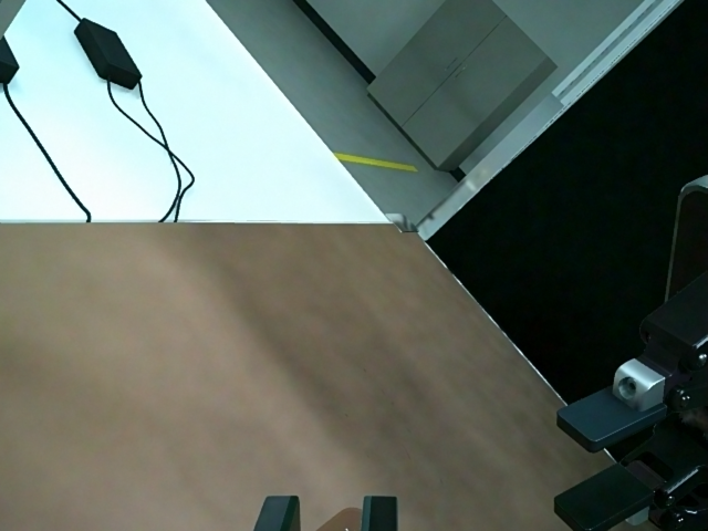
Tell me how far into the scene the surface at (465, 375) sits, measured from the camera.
1.25 m

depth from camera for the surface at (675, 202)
1.45 m

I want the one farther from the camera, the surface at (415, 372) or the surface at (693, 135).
the surface at (693, 135)

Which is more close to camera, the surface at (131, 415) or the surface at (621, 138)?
the surface at (131, 415)

